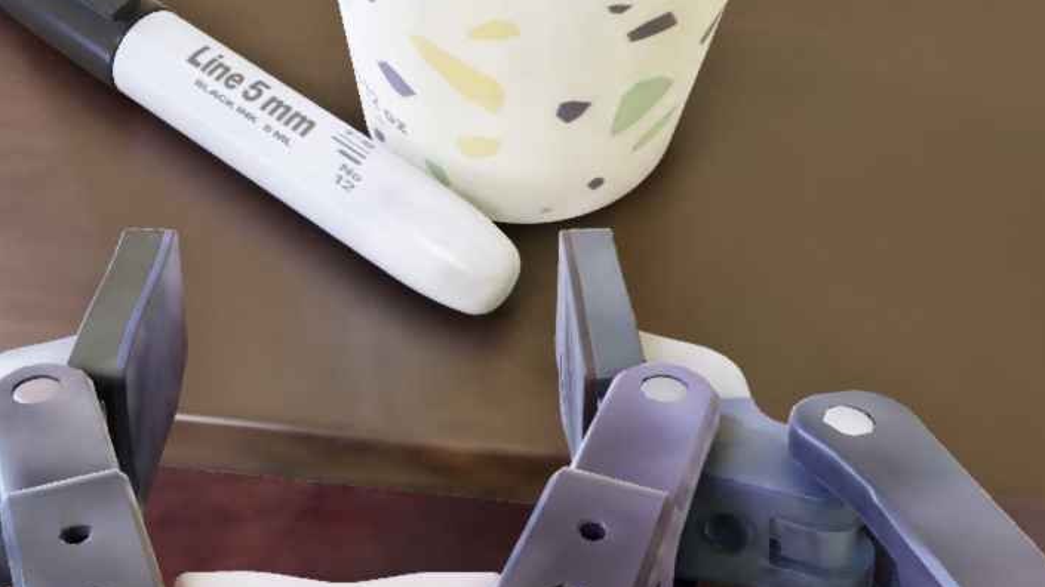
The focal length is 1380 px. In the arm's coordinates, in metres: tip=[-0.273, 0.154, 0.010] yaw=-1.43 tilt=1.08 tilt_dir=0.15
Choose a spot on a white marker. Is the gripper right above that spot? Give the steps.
White marker: pixel (282, 141)
Spot straight below the gripper: (379, 407)
Offset right in the picture ≈ -0.017 m
Offset up in the picture ≈ 0.043 m
Picture right, in the arm's axes = (cos(yaw), sin(yaw)) = (cos(-1.43), sin(-1.43)) = (0.140, -0.990)
Picture up, in the arm's axes = (-sin(yaw), cos(yaw)) = (0.990, 0.140)
Move = offset right × picture right + offset up × picture up = -0.017 × (0.140, -0.990) + 0.043 × (0.990, 0.140) = (0.040, 0.023) m
New position = tip + move = (-0.273, 0.154) + (0.040, 0.023) = (-0.233, 0.177) m
Length of the move = √(0.040² + 0.023²) = 0.046 m
Lined up (within 0.02 m)? 0.046 ≥ 0.02, so no
